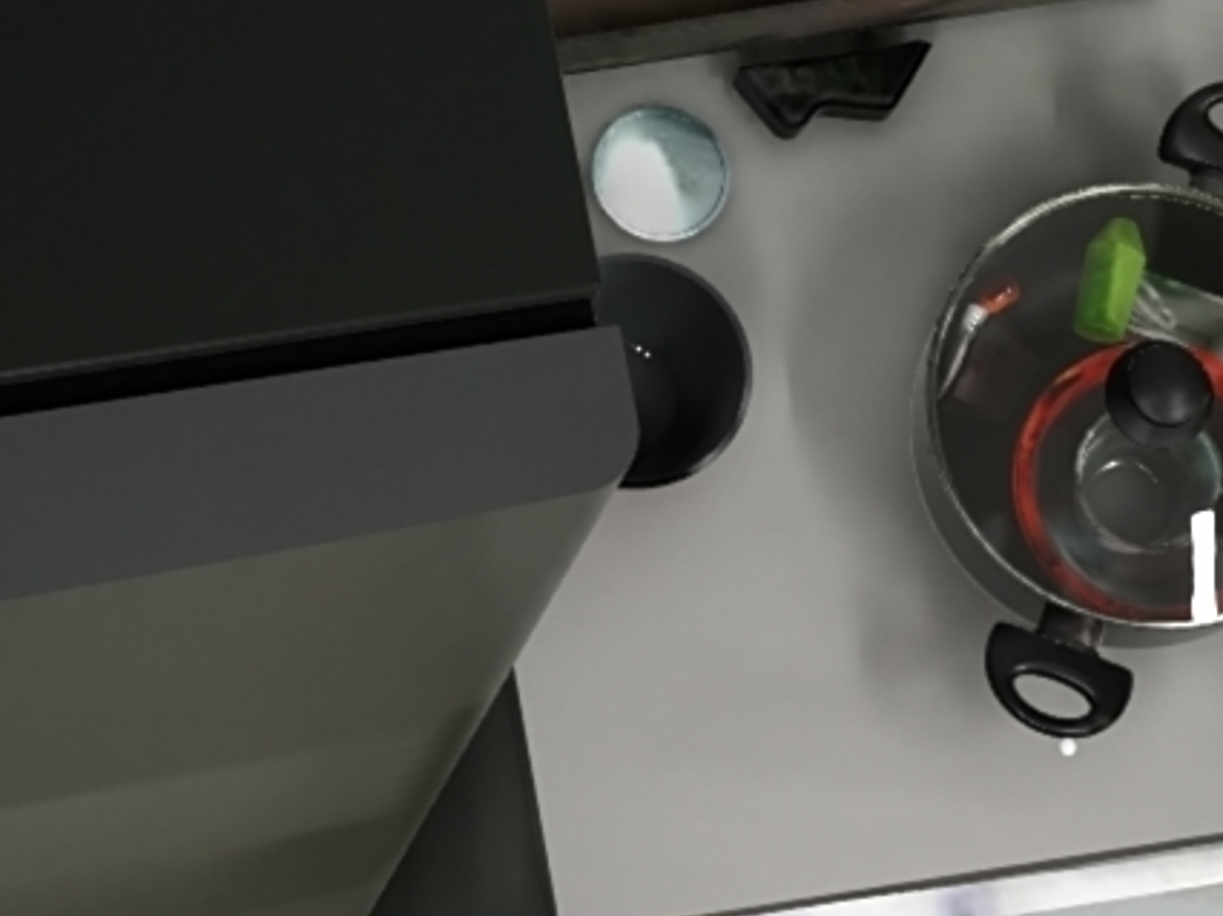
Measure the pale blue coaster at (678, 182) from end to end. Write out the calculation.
True size ~ 7.7 cm
Opposite edges: (592, 173), (729, 173)
Apparent size = 729 - 592 = 137 px
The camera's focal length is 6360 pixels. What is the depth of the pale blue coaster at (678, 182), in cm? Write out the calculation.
Depth = focal length * true size / apparent size = 6360 * 7.7 / 137 = 357.5 cm
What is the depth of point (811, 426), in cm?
351.8
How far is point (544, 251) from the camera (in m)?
2.631
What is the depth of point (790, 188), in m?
3.548
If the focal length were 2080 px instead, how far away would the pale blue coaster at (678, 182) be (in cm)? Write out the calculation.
Depth = focal length * true size / apparent size = 2080 * 7.7 / 137 = 116.9 cm
